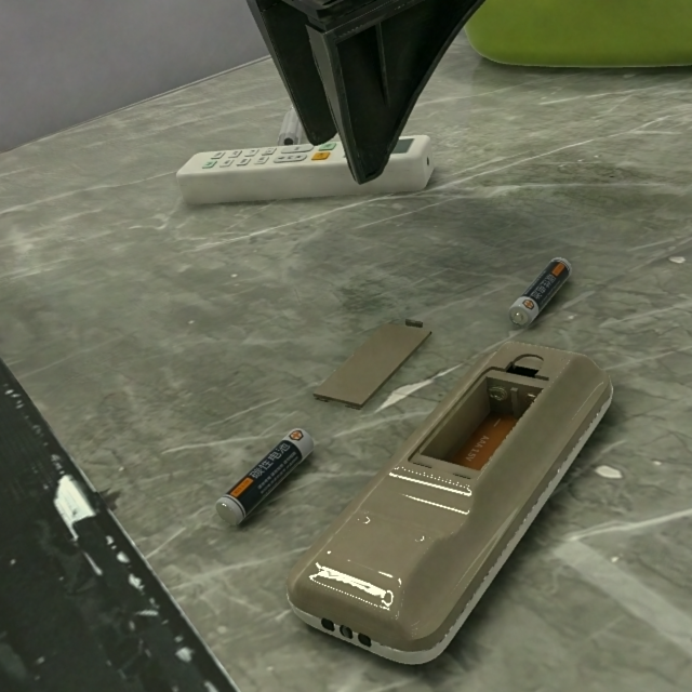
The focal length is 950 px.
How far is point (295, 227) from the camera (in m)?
0.514
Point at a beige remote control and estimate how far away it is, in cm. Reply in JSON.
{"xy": [351, 589], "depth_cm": 25.4}
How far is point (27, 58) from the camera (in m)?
0.775
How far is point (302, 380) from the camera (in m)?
0.384
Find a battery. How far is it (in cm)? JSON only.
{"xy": [255, 488], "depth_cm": 31.7}
